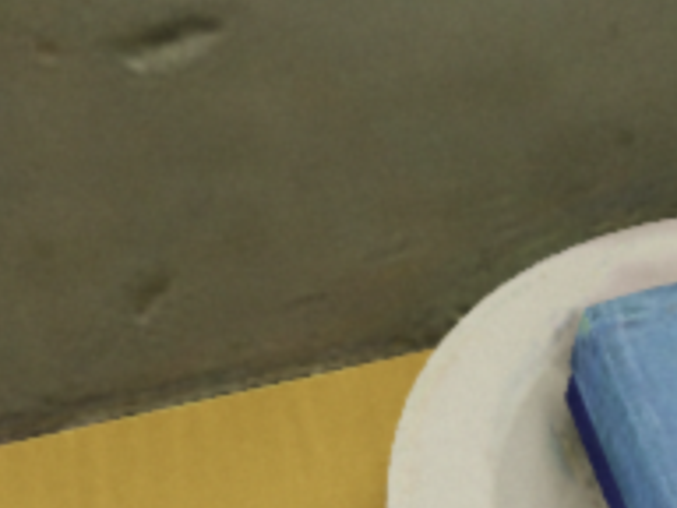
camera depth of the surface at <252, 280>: 14.1 inches.
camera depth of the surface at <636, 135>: 14.0 inches.
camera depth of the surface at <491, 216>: 14.2 inches.
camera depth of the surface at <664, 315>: 11.2 inches.
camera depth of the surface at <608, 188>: 14.2 inches.
